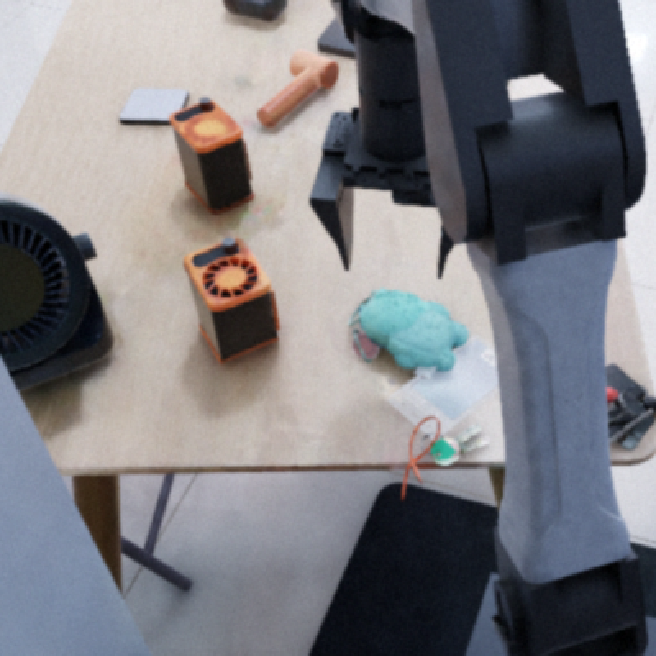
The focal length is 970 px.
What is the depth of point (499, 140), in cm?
43.4
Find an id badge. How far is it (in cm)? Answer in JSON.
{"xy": [451, 399], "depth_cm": 89.1}
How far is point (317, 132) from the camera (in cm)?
116.6
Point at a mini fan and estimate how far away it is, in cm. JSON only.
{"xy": [248, 320], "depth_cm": 88.3}
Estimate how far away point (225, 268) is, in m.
0.874
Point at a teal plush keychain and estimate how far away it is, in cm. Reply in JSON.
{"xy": [414, 345], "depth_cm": 89.4}
